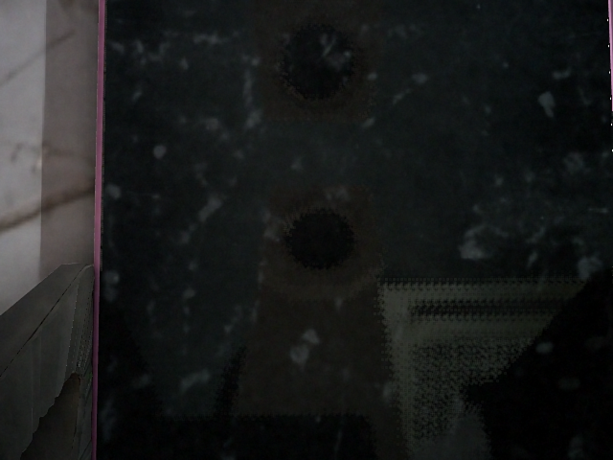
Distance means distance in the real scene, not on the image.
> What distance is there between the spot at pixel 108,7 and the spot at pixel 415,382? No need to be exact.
I'd say 7 cm.
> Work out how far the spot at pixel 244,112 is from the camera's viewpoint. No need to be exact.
About 9 cm from the camera.
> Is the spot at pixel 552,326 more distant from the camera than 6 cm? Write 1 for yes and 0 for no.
1
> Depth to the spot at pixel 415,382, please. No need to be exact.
Its depth is about 9 cm.
